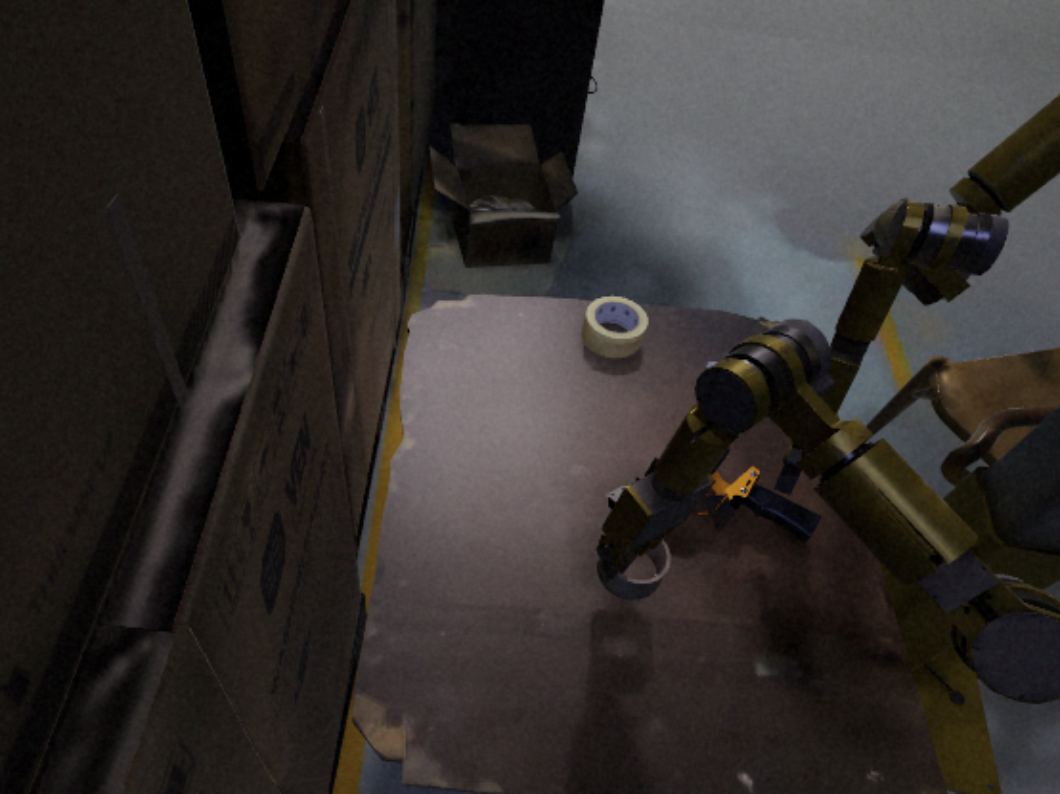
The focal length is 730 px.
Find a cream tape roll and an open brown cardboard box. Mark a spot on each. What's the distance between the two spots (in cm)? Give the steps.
Cream tape roll: at (618, 310), depth ≈ 131.2 cm
Open brown cardboard box: at (527, 207), depth ≈ 255.6 cm
Gap across the image ≈ 70.0 cm
Depth gap = 255.6 - 131.2 = 124.4 cm
Total distance = sqrt(gap across the image^2 + depth gap^2) = sqrt(70.0^2 + 124.4^2) = 142.7 cm
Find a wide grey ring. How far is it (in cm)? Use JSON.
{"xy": [662, 561], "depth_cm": 95.7}
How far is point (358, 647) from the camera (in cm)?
169.6
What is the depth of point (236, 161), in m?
0.802
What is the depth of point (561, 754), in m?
0.908
